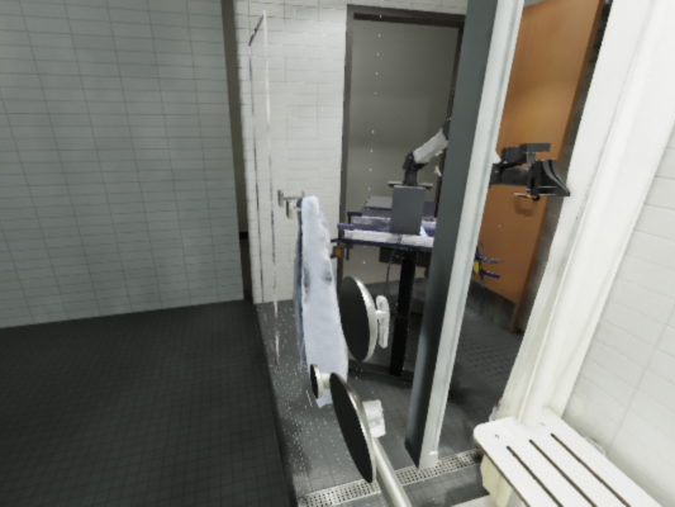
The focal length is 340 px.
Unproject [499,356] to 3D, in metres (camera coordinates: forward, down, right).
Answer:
(2.372, 0.691, 1.075)

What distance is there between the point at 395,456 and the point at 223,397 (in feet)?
3.178

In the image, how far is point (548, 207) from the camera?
2.273m

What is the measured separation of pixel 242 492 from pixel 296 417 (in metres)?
0.445

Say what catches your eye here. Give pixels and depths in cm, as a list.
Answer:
- white shower curtain (603, 164): 90.4 cm

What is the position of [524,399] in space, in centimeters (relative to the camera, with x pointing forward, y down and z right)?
(119.7, 49.2, 62.4)

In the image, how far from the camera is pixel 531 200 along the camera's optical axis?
233.2 cm

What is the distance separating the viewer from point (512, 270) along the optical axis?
2.530 metres

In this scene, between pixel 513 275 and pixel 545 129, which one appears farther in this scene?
pixel 513 275

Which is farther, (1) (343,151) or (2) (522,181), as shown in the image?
(1) (343,151)

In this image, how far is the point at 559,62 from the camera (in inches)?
81.46

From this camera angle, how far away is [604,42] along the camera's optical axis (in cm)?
85.9

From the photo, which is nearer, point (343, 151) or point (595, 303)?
point (595, 303)

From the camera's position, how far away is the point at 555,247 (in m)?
1.055

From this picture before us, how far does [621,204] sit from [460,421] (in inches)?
52.22

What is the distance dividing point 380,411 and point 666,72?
1.055 metres

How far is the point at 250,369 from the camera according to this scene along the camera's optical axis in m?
2.115

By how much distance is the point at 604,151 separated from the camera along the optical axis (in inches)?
35.07
